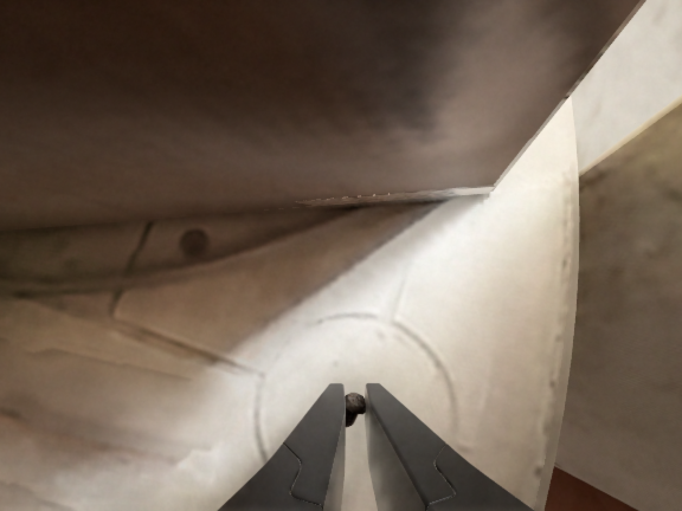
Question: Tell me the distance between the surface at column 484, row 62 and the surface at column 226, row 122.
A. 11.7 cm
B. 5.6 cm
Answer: B.

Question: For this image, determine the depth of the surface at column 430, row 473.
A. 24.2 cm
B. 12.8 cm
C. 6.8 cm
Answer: C.

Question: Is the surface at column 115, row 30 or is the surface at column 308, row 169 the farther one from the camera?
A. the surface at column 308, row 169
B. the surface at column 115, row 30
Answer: A.

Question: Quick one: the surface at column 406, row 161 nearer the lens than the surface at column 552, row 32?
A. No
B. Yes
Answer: A.

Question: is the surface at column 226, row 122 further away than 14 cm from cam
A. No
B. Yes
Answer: A.

